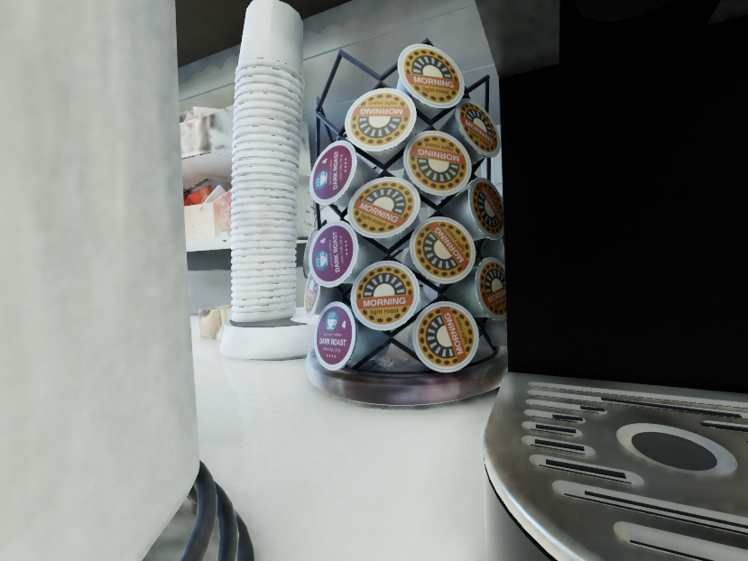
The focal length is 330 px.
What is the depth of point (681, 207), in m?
0.149
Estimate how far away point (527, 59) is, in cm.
16.1
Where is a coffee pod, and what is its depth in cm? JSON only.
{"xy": [454, 343], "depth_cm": 23.3}
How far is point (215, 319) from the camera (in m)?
0.477
